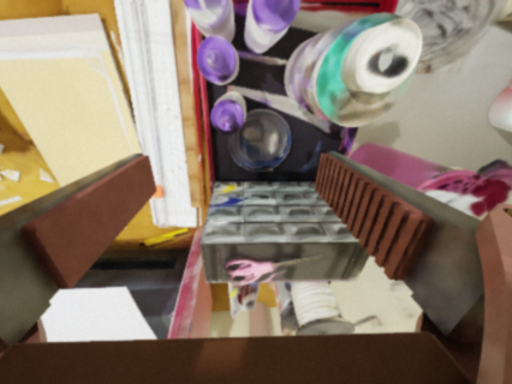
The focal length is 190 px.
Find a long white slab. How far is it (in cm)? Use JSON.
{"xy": [166, 121], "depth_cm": 29.2}
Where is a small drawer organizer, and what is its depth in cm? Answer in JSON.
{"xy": [244, 210], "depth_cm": 27.3}
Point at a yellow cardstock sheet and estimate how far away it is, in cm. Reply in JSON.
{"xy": [72, 85], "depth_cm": 26.2}
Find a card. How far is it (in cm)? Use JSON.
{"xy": [85, 27], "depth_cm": 23.3}
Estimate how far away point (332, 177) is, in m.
0.080
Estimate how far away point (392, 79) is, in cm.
13.6
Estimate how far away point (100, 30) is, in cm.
23.5
